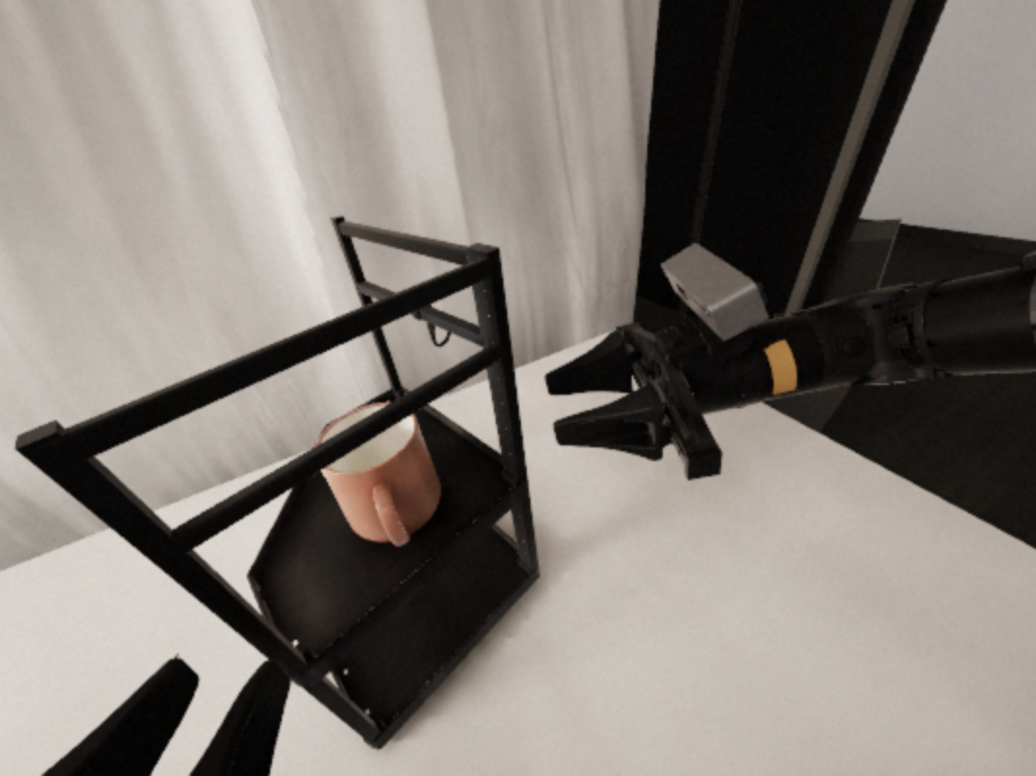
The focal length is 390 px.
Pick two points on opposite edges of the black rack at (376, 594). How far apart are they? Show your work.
Physical size ~ 23.9 cm
Edge pixels: (200, 600), (496, 247)
Size in the image = sqrt((496 - 200)**2 + (600 - 247)**2) = 461 px
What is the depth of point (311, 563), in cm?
32.3
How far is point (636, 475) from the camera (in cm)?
56.1
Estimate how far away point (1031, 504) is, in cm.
121.2
